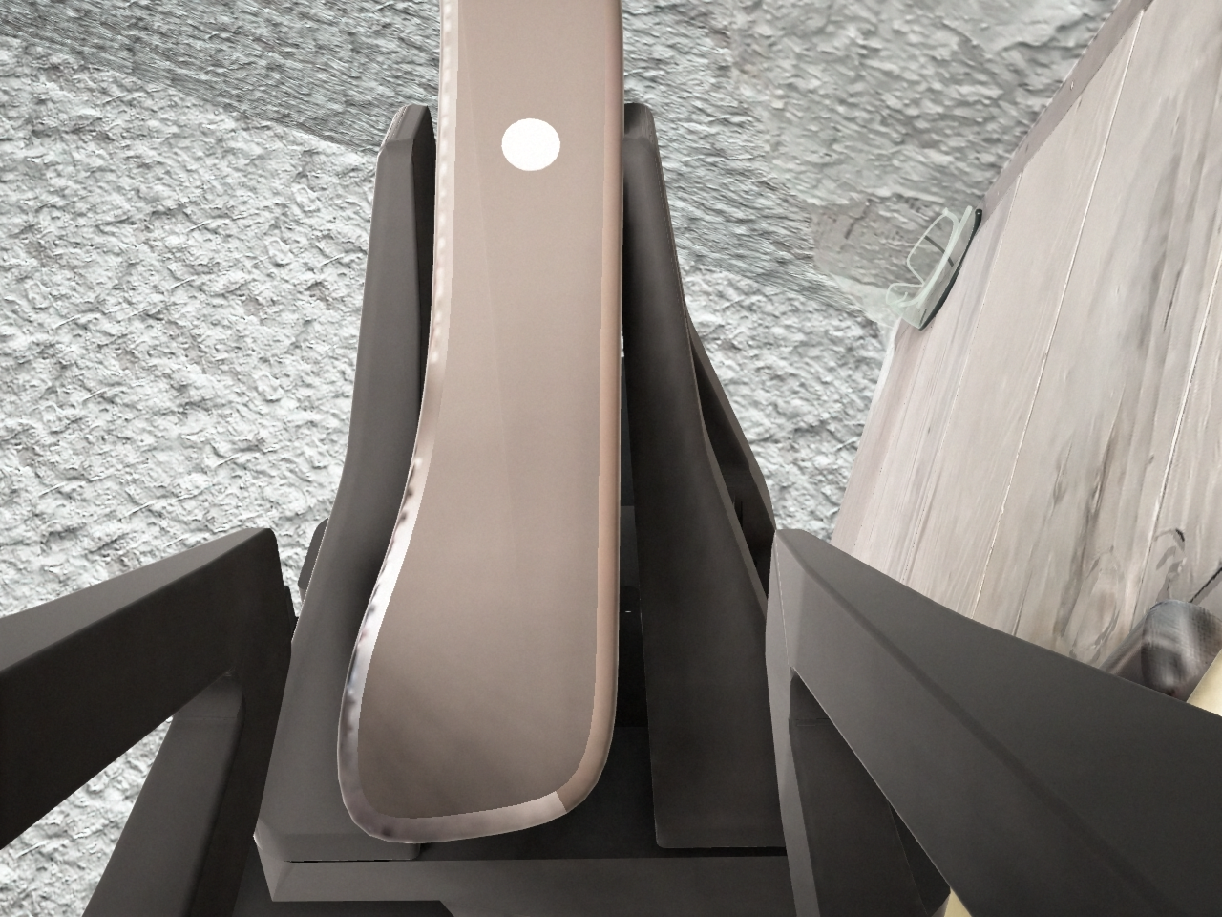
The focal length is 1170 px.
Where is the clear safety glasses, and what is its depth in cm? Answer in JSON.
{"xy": [958, 223], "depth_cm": 100.8}
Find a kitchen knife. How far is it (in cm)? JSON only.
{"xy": [453, 609], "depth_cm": 10.0}
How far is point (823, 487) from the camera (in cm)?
130.7
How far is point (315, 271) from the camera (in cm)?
137.3
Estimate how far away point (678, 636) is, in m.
0.13
